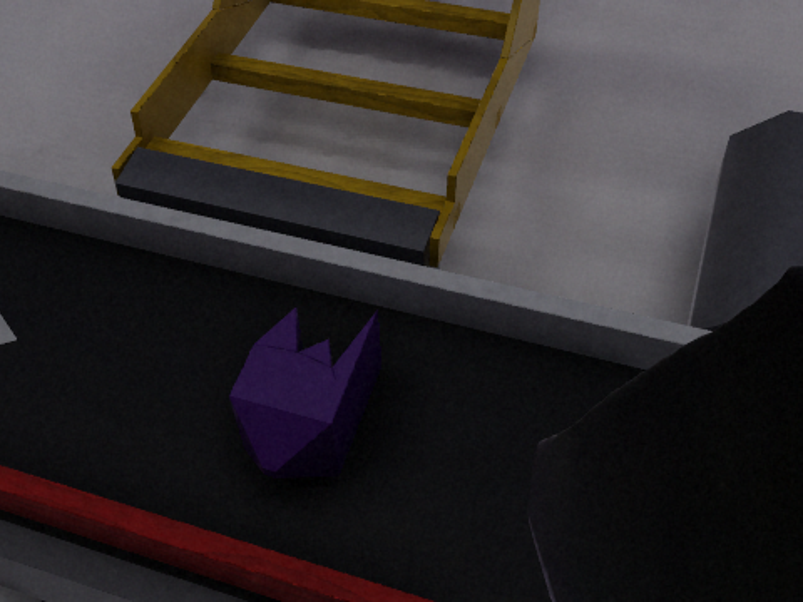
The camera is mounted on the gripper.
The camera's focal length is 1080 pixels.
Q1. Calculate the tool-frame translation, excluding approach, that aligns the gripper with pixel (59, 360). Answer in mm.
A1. Left by 71 mm / down by 104 mm

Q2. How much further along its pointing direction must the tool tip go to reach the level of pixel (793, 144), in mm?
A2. Around 224 mm

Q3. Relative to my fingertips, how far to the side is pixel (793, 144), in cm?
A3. Right by 16.3 cm

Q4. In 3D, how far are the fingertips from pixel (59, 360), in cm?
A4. Around 23.3 cm

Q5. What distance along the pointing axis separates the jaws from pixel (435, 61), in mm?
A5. Around 353 mm

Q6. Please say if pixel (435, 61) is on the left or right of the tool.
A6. Right

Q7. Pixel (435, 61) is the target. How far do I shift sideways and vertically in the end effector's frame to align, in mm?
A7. Right by 63 mm / down by 46 mm

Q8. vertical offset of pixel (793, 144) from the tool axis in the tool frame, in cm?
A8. Down by 4.1 cm

